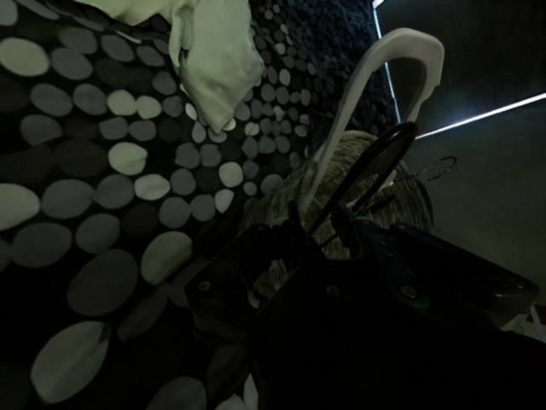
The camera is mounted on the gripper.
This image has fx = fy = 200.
Ignoring left-right and up-down, how far ahead of the fingers along the gripper's pointing direction is pixel (241, 17)?
A. 1140 millimetres
B. 625 millimetres
C. 2081 millimetres
D. 342 millimetres
D
How far from the tips of my gripper is pixel (113, 253)?
A. 295 millimetres
B. 107 millimetres
C. 178 millimetres
A
Looking through the gripper camera, what's the vertical distance between the gripper's aim line and pixel (182, 222)?
A. down: 97 millimetres
B. up: 97 millimetres
A
Operator question: is pixel (182, 222) to the gripper's left in this view?
A. Yes
B. No
A
Relative to the claw's center line in the wrist camera, how far up or down is pixel (241, 17)?
A. up: 242 millimetres
B. down: 242 millimetres
A
Quick one: depth of pixel (182, 222)?
A. 351 millimetres
B. 706 millimetres
A
